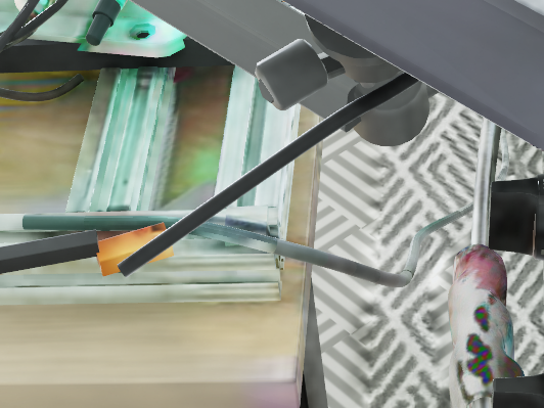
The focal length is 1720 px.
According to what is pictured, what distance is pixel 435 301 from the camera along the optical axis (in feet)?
6.98

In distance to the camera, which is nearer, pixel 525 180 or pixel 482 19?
pixel 482 19

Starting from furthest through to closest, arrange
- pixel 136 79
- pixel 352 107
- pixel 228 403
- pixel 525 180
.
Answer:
pixel 136 79, pixel 525 180, pixel 228 403, pixel 352 107

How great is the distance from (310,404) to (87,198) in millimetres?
401

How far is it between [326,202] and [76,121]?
1205 millimetres

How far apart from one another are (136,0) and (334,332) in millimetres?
1536

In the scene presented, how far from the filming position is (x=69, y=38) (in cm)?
106.3

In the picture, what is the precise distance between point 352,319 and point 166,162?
108.7 cm

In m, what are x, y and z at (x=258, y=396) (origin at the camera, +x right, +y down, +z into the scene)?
(-0.007, 0.103, 0.927)

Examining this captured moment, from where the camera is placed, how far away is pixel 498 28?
0.41 meters

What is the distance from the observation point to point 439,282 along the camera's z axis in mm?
2152

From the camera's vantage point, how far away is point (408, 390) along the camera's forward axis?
202.4 cm

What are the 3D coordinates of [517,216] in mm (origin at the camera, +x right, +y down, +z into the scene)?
(143, 7, 998)

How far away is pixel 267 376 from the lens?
920mm

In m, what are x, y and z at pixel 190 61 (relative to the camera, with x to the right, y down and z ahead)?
(-0.050, -0.088, 1.065)

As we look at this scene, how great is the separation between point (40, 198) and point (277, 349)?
0.20m

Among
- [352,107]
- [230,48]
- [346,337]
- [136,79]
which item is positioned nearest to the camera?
[352,107]

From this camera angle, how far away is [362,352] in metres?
2.08

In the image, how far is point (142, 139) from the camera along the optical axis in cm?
101.9

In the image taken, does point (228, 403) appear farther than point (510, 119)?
Yes

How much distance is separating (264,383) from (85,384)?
98mm

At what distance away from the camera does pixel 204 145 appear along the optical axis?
3.501 feet
